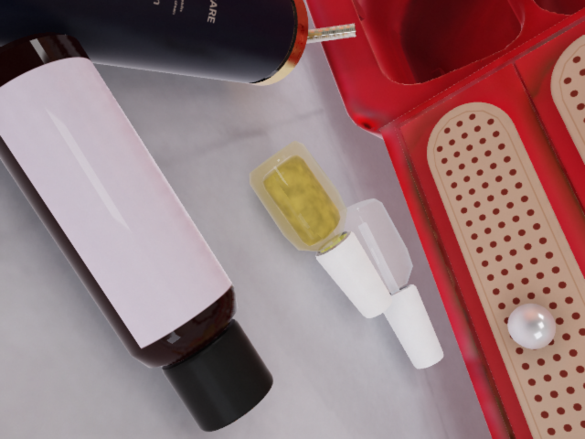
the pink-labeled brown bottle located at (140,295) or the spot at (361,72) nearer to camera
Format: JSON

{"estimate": "pink-labeled brown bottle located at (140,295)"}

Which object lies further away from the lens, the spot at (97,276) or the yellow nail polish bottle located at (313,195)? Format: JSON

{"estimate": "yellow nail polish bottle located at (313,195)"}

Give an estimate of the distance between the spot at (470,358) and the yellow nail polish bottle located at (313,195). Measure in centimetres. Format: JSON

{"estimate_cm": 9.5}

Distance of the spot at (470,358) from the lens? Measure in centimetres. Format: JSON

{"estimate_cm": 23.1}

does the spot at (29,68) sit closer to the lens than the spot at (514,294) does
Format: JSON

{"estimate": true}

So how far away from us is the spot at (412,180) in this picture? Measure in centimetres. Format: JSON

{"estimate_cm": 25.7}

